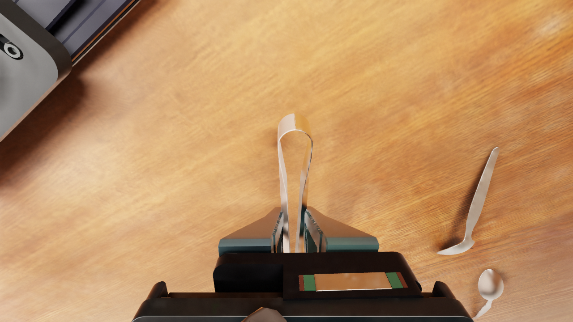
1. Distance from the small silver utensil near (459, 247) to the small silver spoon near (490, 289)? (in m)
Approximately 0.11 m.
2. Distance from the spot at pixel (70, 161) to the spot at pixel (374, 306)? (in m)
Approximately 0.21 m.
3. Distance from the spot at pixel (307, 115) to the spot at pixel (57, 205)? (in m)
Approximately 0.21 m.
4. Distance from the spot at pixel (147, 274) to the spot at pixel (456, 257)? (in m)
Approximately 0.32 m.
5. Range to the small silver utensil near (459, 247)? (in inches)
Approximately 9 in.
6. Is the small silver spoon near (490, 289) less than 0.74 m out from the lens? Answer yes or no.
Yes.
